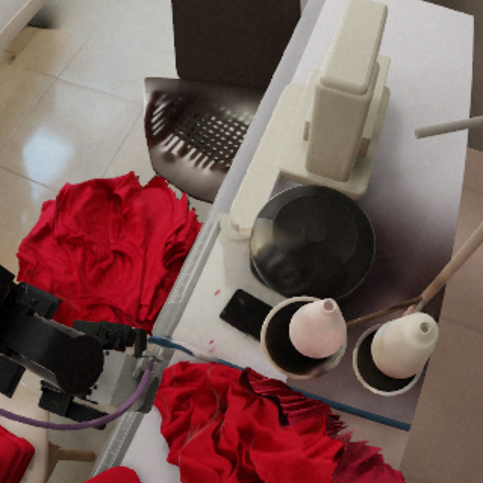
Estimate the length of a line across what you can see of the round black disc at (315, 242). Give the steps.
Physical span ≈ 23.7 cm
Endpoints: (251, 240), (375, 244)
Apparent span = √((375 − 251)² + (244 − 240)²) = 124 px
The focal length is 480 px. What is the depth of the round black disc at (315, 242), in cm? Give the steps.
Depth = focal length × physical span / apparent span = 480 × 23.7 / 124 = 91.7 cm
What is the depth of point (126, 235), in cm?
119.6
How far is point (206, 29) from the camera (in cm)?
146.7
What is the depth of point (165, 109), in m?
1.57
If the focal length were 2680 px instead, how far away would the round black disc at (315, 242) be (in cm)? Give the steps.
Depth = focal length × physical span / apparent span = 2680 × 23.7 / 124 = 512.2 cm
